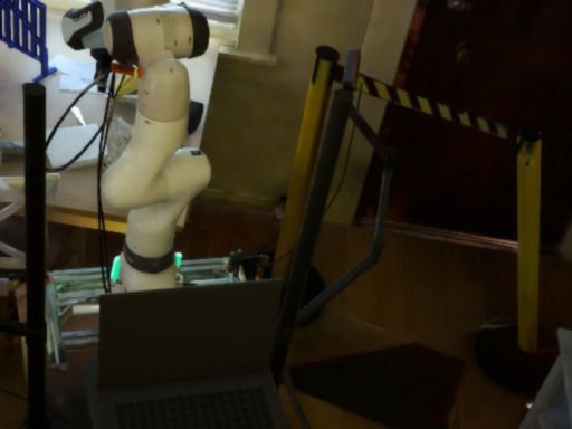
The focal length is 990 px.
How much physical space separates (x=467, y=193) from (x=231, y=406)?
2.030 metres

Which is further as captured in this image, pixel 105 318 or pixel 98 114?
pixel 98 114

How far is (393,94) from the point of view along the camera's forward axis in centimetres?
284.0

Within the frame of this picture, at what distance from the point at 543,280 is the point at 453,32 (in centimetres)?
109.6

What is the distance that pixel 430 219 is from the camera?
3.869 metres

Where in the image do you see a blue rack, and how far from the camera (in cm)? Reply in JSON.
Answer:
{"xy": [11, 5], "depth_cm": 292.9}

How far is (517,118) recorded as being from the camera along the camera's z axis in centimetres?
354.0

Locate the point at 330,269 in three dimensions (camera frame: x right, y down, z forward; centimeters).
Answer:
(16.3, 20.5, 367.7)

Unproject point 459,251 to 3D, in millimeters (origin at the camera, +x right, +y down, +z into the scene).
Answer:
(677, 146, 3869)

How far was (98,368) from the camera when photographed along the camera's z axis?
1.898 meters

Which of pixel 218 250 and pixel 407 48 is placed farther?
pixel 218 250

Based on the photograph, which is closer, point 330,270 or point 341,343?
point 341,343

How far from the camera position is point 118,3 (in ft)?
6.929

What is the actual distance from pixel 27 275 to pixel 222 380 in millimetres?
453

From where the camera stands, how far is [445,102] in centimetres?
351.0

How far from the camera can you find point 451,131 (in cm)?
359.3

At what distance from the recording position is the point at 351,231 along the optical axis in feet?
12.630

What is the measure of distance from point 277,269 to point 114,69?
5.002 ft
